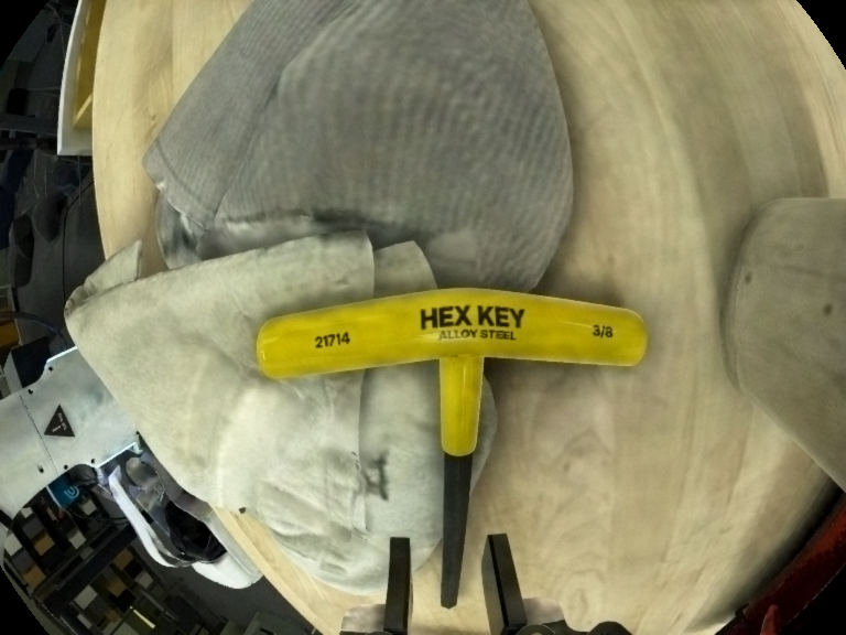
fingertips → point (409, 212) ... 115 millimeters
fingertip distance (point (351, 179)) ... 125 millimeters
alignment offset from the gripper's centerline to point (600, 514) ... right: 83 millimeters and down: 26 millimeters
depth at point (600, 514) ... 138 millimeters
